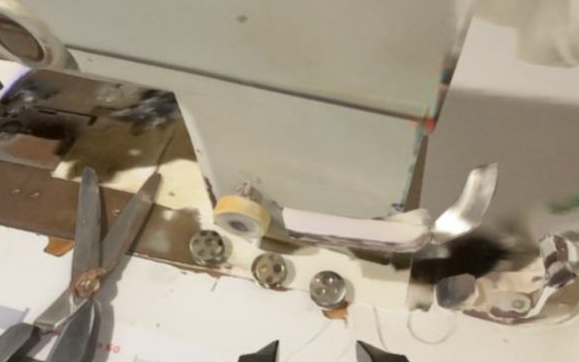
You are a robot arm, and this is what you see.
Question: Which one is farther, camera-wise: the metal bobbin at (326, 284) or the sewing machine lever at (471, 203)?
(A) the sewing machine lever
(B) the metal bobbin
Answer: B

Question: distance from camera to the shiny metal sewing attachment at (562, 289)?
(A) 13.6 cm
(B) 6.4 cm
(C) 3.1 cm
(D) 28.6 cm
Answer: D

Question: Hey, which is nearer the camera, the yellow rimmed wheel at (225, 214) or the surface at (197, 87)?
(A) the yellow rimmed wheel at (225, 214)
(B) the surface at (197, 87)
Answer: B

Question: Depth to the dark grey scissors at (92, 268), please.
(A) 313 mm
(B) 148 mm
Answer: A

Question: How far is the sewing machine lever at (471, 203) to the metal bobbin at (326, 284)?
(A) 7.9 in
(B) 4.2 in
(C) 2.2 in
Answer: B

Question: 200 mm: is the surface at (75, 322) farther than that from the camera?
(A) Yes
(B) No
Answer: A

